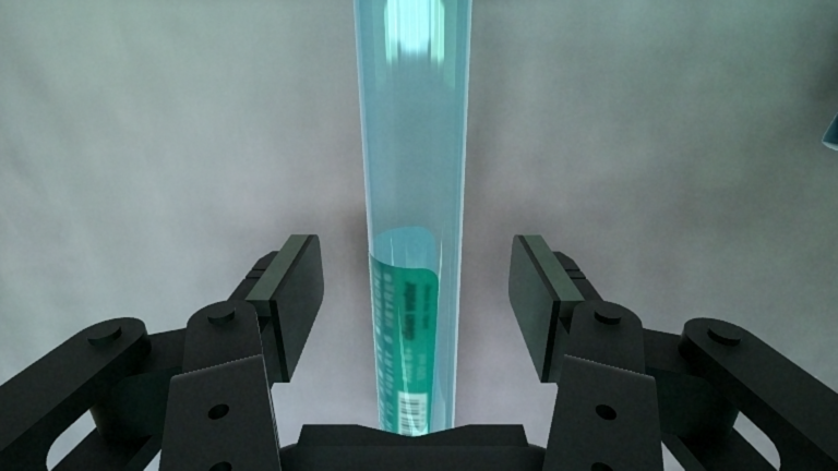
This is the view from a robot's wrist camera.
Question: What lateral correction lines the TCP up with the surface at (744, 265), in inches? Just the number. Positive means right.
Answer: +5

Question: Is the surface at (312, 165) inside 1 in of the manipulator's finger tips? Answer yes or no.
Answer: No

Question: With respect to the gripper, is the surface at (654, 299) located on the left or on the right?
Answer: right

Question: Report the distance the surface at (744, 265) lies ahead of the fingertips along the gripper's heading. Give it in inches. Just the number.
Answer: 1

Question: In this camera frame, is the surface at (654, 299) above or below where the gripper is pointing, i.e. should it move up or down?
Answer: down

